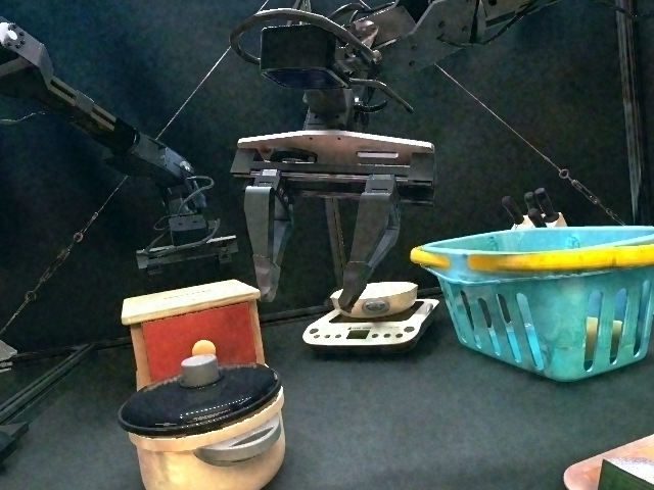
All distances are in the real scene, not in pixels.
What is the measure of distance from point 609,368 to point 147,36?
2.662 feet

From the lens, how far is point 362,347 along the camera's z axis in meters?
0.568

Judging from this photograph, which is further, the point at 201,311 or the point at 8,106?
the point at 8,106

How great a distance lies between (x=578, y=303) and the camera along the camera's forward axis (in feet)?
1.331

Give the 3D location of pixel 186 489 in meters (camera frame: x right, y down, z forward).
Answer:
(-0.091, 0.158, 0.303)

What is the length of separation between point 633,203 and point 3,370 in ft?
3.813

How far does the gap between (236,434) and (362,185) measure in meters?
0.194

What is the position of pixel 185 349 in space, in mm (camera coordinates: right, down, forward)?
(-153, 114, 510)

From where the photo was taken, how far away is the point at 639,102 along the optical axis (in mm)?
885

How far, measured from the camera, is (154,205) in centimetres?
80.7

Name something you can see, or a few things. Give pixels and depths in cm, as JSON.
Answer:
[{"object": "light blue basket", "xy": [535, 282], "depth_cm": 41.4}, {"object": "toy knife", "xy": [519, 218], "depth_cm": 75.7}, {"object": "toy sharpening steel", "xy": [551, 214], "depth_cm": 71.8}, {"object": "dark pot lid", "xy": [170, 405], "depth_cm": 31.7}]

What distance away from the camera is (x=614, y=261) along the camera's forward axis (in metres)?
0.378

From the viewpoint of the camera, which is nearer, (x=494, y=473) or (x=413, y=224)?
(x=494, y=473)

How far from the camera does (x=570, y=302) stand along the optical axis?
406mm

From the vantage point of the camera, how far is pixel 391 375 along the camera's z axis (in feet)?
1.683

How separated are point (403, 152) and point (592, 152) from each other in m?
0.749

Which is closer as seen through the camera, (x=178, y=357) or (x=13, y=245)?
(x=178, y=357)

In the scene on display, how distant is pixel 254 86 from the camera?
2.684 ft
